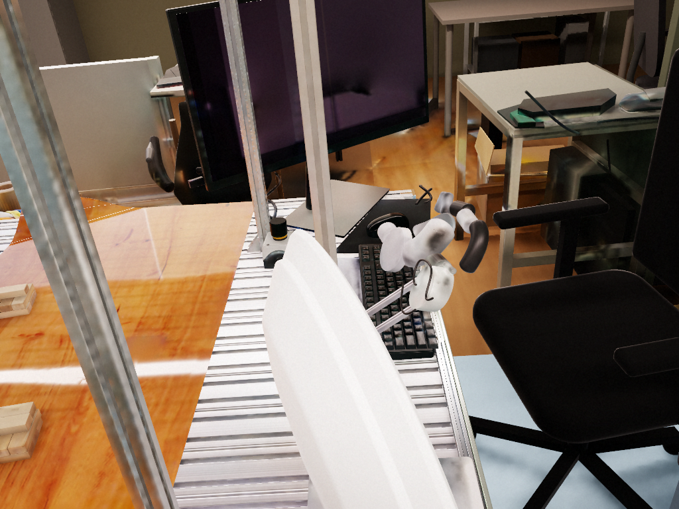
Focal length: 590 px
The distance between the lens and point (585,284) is 156 centimetres.
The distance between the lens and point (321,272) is 44 centimetres.
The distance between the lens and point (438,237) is 77 centimetres.
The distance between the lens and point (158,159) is 251 centimetres.
